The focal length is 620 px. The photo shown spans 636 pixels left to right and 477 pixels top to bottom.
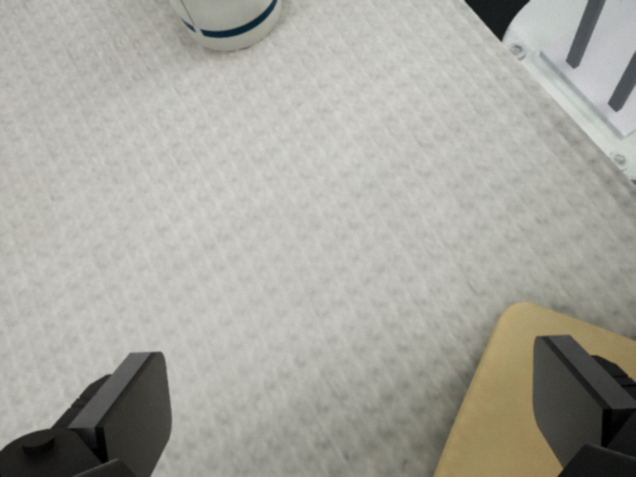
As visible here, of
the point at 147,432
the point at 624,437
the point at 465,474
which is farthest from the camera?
the point at 465,474

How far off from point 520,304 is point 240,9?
183mm

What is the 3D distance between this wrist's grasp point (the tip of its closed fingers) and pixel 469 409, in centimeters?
7.8

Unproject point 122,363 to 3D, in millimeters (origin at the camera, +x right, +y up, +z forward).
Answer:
(-42, -27, 134)

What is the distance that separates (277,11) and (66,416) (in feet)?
0.805

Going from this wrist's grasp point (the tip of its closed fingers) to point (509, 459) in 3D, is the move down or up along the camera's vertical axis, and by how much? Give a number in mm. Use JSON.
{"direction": "down", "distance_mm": 40}

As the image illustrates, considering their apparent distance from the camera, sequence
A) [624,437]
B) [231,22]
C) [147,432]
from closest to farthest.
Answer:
[624,437] < [147,432] < [231,22]

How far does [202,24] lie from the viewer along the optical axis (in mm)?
296

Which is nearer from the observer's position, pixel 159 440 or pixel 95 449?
pixel 95 449

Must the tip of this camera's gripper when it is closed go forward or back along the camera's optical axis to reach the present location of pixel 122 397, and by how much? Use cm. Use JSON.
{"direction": "back", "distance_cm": 3.2}

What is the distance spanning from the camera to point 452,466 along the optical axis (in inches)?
7.96

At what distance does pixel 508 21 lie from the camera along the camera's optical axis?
72.7cm

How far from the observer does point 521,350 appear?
212 mm

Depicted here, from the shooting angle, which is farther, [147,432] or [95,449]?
[147,432]

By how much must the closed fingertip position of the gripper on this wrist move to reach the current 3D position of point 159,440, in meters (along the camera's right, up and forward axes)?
(-0.043, -0.013, -0.012)

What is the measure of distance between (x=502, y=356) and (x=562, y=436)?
9.0 centimetres

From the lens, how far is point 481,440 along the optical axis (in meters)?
0.204

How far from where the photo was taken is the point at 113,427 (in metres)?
0.111

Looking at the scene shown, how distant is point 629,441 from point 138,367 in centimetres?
9.4

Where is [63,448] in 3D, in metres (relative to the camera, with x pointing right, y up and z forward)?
(-0.041, -0.034, 0.099)

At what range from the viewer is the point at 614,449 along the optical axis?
0.090 metres

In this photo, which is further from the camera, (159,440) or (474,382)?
(474,382)

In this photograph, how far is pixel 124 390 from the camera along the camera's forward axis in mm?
121

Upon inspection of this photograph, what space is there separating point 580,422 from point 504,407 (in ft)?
0.316

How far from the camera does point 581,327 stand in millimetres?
212

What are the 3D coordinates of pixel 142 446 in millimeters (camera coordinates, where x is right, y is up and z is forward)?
(-36, -43, 126)
